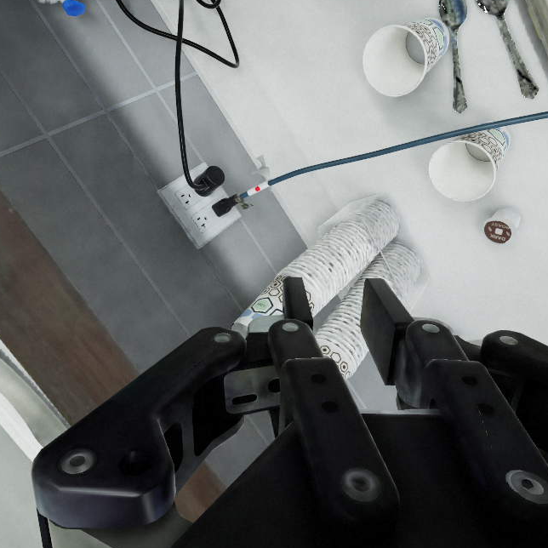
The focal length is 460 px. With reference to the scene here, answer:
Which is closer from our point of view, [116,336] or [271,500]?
[271,500]

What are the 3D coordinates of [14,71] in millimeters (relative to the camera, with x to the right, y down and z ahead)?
(-371, -288, 633)

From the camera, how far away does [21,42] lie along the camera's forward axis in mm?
646

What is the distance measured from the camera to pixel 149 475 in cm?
7.6

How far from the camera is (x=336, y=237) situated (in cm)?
78.0

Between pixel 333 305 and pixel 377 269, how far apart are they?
4.79 inches

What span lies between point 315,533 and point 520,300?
851mm

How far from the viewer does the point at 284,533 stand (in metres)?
0.070

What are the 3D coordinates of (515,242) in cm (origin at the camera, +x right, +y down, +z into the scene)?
(39.1, -5.1, 75.4)

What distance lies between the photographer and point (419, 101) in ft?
2.353

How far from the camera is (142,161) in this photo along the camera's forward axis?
28.61 inches

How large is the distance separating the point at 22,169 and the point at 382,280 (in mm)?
613

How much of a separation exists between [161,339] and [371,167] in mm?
480

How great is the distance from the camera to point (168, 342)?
0.700 metres

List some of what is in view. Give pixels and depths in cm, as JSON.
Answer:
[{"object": "coffee pod", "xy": [501, 231], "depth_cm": 70.8}, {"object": "white plate", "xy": [14, 416], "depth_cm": 27.6}, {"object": "patterned paper cup", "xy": [476, 152], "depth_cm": 69.9}]

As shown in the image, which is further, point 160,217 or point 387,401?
point 387,401

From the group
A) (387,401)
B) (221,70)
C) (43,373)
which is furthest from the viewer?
(387,401)

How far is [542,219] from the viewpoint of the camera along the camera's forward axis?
27.79 inches
